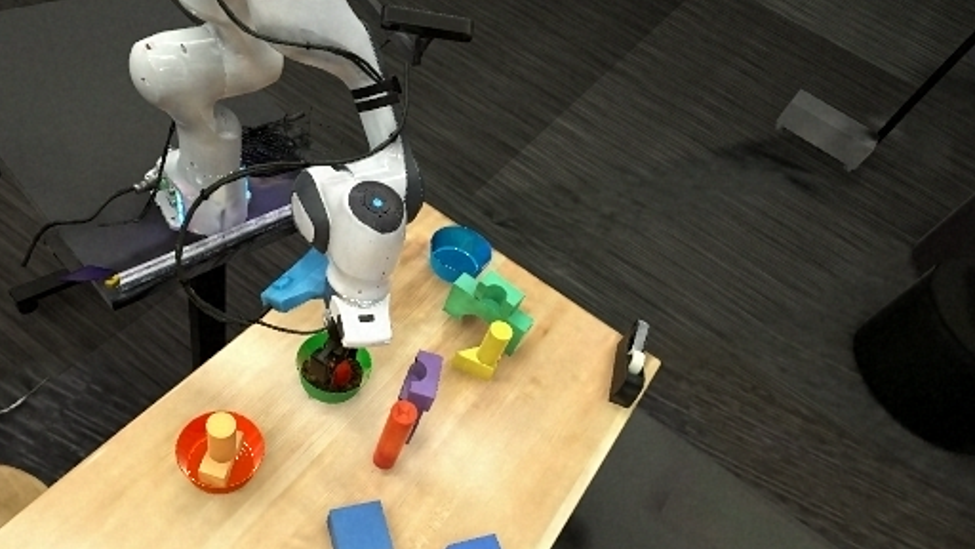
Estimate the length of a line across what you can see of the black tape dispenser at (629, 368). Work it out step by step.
True span ≈ 16.8 cm
Edges: (623, 407), (637, 320)
Apparent span = √((637 − 623)² + (407 − 320)²) = 88 px
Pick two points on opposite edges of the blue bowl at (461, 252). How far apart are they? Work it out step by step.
True span ≈ 11.7 cm
Edges: (430, 254), (490, 254)
Apparent span = 490 − 430 = 60 px
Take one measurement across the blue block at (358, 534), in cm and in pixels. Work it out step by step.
True span ≈ 8.0 cm
Edges: (331, 541), (388, 528)
Apparent span = √((388 − 331)² + (541 − 528)²) = 58 px
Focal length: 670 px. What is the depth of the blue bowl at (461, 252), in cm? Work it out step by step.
Distance = focal length × true span / apparent span = 670 × 11.7 / 60 = 130.6 cm
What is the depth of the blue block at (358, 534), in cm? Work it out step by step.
Distance = focal length × true span / apparent span = 670 × 8.0 / 58 = 92.4 cm
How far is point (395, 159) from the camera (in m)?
0.866
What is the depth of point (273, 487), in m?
0.968
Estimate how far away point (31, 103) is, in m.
1.437
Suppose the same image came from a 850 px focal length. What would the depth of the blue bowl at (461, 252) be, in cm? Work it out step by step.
Distance = focal length × true span / apparent span = 850 × 11.7 / 60 = 165.8 cm
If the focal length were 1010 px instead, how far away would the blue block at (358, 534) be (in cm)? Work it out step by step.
Distance = focal length × true span / apparent span = 1010 × 8.0 / 58 = 139.3 cm
